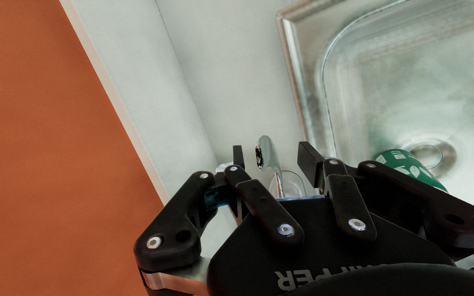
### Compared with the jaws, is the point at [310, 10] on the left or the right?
right

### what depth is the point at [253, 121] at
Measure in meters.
0.249

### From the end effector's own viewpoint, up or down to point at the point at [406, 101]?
up

